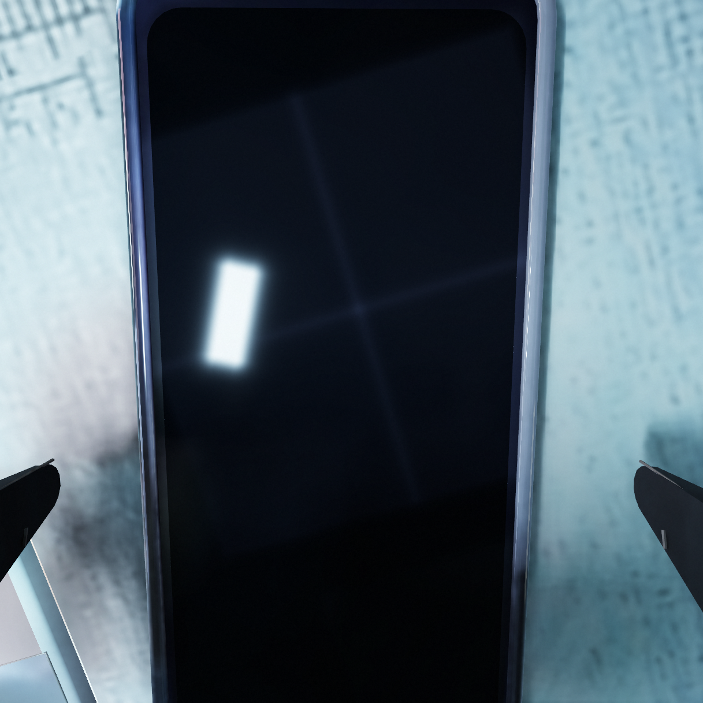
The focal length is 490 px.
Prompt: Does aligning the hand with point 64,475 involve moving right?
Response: Nope.

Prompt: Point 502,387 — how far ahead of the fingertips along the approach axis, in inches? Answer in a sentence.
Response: Counting only the direction the gripper points, point 502,387 is ahead of the jaw tips by 0.3 inches.

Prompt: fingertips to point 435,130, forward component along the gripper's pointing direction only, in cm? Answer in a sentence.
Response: The remaining forward travel before the fingers are even with point 435,130 is 1.5 centimeters.

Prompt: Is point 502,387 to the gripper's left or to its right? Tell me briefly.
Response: Relative to the gripper, point 502,387 is on the right.

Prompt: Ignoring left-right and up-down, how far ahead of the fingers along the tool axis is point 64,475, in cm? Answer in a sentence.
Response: Only counting the approach direction, point 64,475 is forward of the fingertip plane by 1.3 centimeters.

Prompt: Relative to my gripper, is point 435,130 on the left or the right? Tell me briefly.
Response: Relative to my fingers, point 435,130 is on my right.

